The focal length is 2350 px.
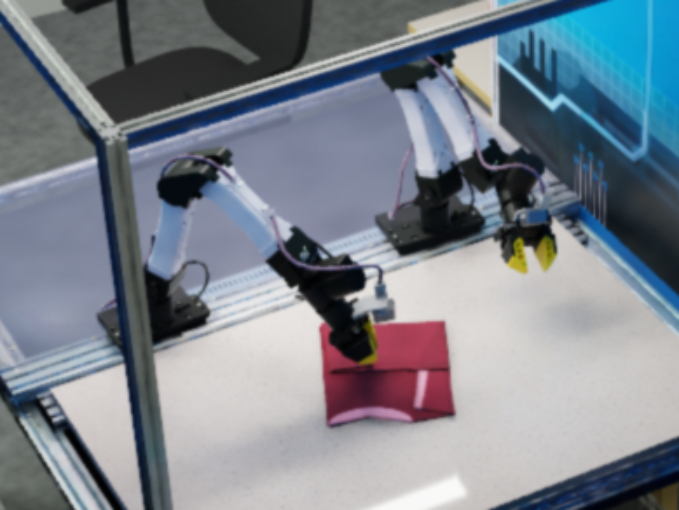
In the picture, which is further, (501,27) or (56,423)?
(56,423)

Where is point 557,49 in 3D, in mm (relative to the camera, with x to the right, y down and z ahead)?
(440, -414, 4760)

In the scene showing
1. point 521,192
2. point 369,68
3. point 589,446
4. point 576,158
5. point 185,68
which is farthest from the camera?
point 185,68

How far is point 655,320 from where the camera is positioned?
4.530m

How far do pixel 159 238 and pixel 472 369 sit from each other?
2.093ft

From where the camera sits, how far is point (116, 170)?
10.897 ft

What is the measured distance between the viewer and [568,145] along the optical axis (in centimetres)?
485.1

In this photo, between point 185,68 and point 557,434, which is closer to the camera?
point 557,434

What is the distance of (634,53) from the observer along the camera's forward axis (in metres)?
4.474

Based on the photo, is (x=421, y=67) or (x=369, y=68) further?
(x=421, y=67)

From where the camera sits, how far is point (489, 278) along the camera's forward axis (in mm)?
4666

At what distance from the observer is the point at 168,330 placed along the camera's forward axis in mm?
4553

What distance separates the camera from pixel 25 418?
4471 mm

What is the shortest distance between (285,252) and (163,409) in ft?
1.325

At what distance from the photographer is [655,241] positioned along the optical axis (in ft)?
15.197

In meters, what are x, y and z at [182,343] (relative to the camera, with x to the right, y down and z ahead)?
(-0.307, 0.172, 4.585)

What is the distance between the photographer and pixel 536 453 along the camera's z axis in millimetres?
4235

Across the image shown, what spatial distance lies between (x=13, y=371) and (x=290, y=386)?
543 millimetres

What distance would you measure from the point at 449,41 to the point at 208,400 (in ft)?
3.764

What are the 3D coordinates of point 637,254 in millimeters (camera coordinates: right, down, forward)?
(596, -2, 4716)

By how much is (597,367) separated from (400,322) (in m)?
0.401

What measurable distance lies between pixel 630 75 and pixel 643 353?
20.95 inches

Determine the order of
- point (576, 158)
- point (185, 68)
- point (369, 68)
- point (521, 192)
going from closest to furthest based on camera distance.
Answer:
point (369, 68)
point (521, 192)
point (576, 158)
point (185, 68)
